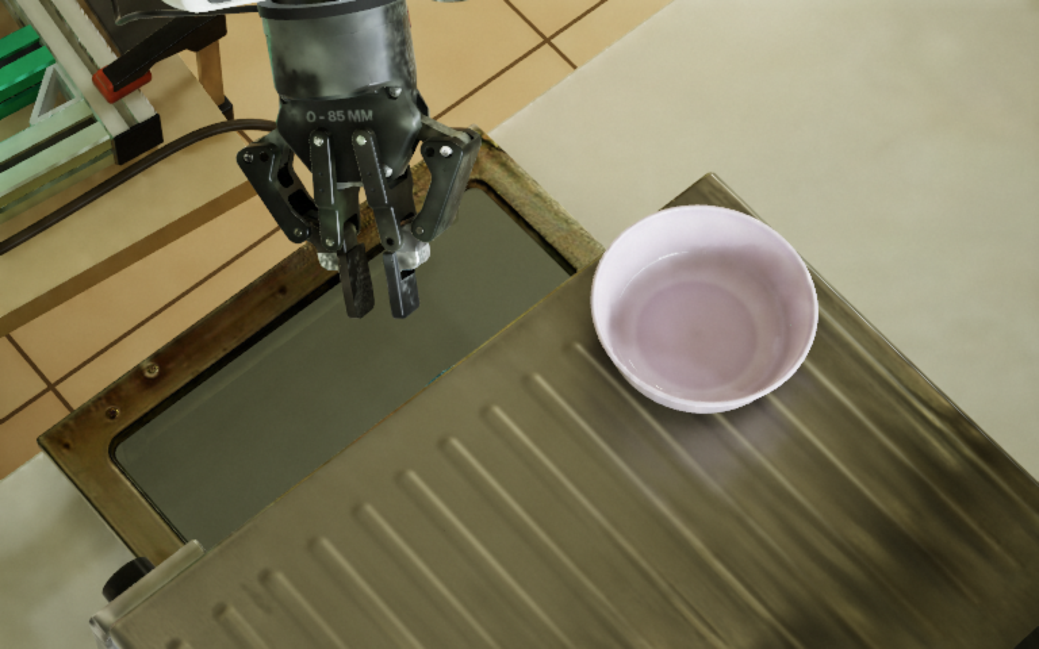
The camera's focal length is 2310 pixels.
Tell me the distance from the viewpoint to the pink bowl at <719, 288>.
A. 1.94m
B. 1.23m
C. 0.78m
B
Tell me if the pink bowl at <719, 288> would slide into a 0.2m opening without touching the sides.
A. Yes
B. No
A
